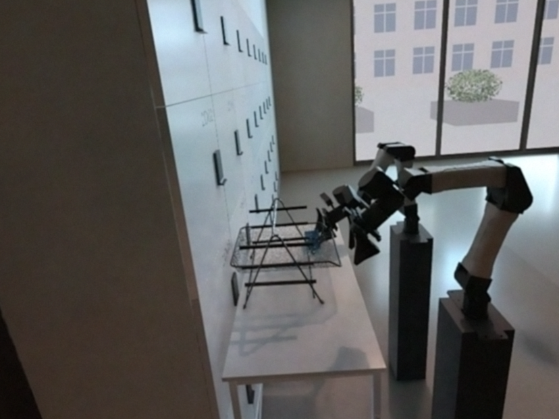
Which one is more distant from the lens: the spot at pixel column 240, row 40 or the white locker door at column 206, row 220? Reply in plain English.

Between the spot at pixel column 240, row 40 and the white locker door at column 206, row 220, the more distant from the lens is the spot at pixel column 240, row 40.

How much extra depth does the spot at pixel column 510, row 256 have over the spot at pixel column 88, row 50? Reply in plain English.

Subtracting the depth of the spot at pixel column 88, row 50 from that of the spot at pixel column 510, row 256 gives 75.1 inches.

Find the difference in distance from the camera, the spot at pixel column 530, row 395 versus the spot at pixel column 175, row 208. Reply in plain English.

Measured from the camera, the spot at pixel column 530, row 395 sits behind the spot at pixel column 175, row 208 by 33.3 inches.

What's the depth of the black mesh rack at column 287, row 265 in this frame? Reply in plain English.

Seen from the camera, the black mesh rack at column 287, row 265 lies at a depth of 39.4 inches.

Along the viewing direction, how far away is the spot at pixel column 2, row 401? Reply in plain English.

The range from the camera to the spot at pixel column 2, row 401 is 32.3 inches.

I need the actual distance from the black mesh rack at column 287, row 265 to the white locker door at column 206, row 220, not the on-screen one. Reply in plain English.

The vector from the black mesh rack at column 287, row 265 to the white locker door at column 206, row 220 has a length of 11.7 inches.

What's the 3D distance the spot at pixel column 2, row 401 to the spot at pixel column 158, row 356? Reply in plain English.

The spot at pixel column 158, row 356 lies at a distance from the spot at pixel column 2, row 401 of about 13.7 inches.

